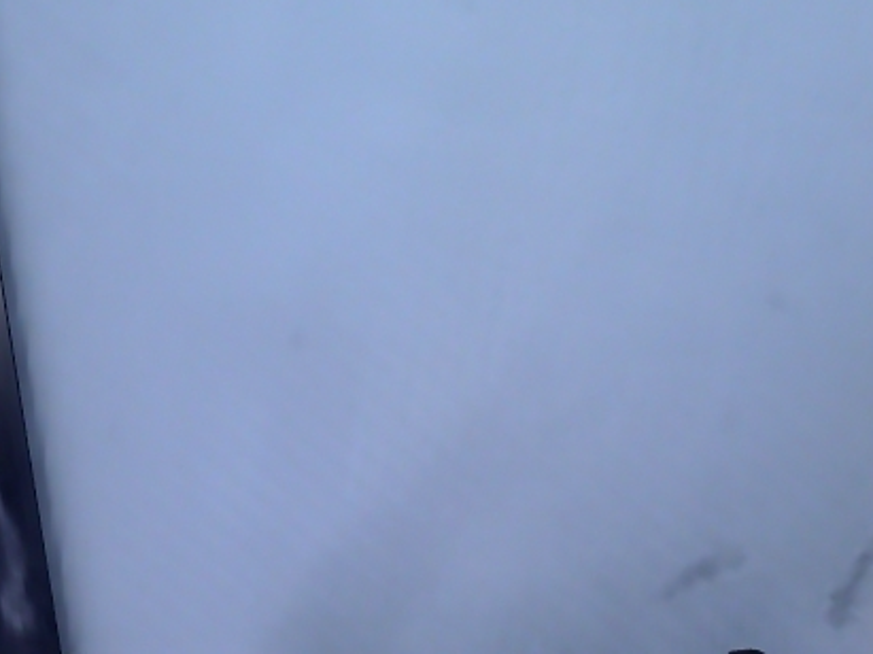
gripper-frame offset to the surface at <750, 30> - right: 3 centimetres; up: 6 centimetres; forward: 3 centimetres
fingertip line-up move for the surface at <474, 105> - right: 0 centimetres; up: 5 centimetres
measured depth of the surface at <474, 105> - 11 centimetres
